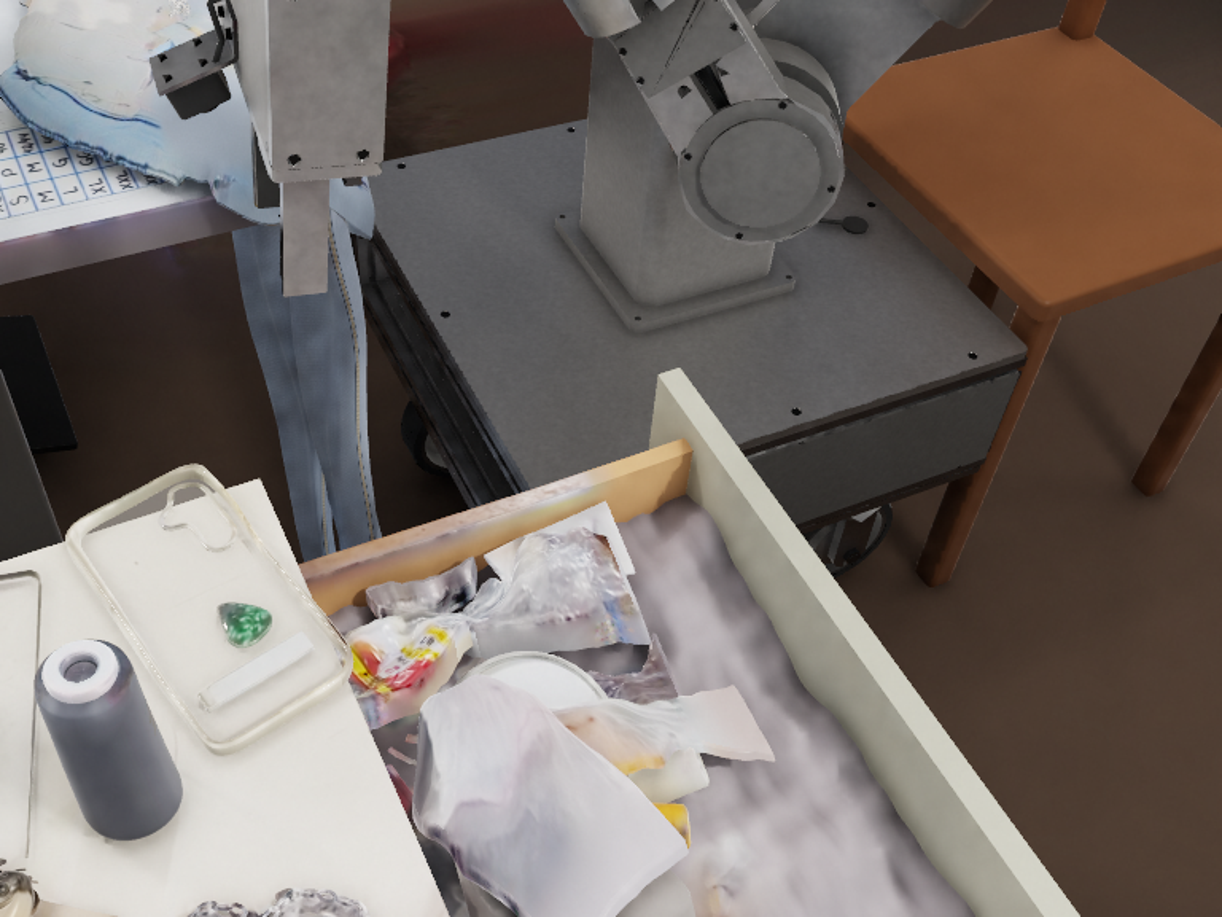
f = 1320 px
Input: Is the breadth of the clear phone case smaller than 3 centimetres?
Output: no
Input: Is the clear phone case or is the dark gray thread cone at (85, 694) the farther one from the camera?
Output: the clear phone case
